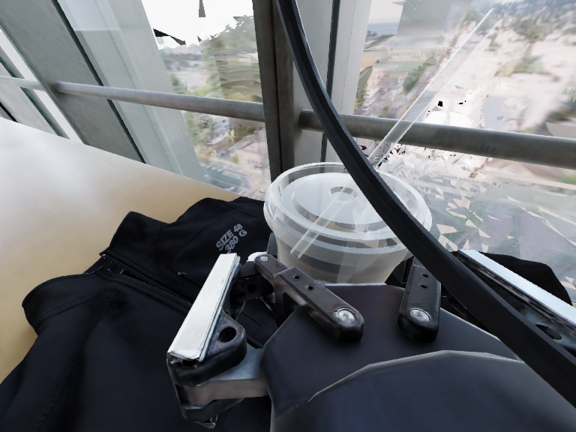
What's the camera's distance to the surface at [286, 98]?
approximately 13.5 inches
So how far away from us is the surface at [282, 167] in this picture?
approximately 17.6 inches
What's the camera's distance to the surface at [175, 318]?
approximately 9.6 inches
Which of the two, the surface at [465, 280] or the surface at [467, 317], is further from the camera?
the surface at [467, 317]
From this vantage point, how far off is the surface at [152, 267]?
approximately 12.0 inches
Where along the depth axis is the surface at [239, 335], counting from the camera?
approximately 2.7 inches
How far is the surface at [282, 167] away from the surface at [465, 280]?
approximately 17.0 inches
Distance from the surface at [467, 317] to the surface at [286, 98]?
approximately 14.2 inches
